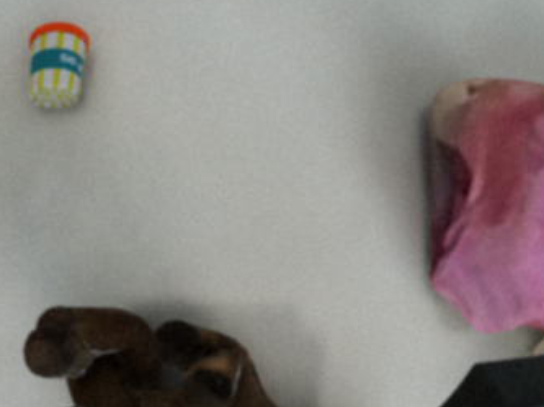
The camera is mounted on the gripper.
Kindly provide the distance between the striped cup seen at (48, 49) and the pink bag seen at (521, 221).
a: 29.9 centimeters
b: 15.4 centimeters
a

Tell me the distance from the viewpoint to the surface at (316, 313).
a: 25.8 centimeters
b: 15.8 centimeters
a

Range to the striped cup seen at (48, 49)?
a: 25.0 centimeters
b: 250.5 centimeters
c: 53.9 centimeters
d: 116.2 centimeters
a

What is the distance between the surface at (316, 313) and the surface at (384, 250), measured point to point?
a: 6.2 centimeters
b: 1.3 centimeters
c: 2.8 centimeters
a

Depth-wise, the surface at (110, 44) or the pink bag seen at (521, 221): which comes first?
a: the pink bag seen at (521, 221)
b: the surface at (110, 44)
a

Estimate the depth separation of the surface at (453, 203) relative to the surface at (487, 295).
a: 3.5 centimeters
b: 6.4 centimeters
a

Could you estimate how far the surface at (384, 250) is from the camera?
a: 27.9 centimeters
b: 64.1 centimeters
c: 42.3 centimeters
a

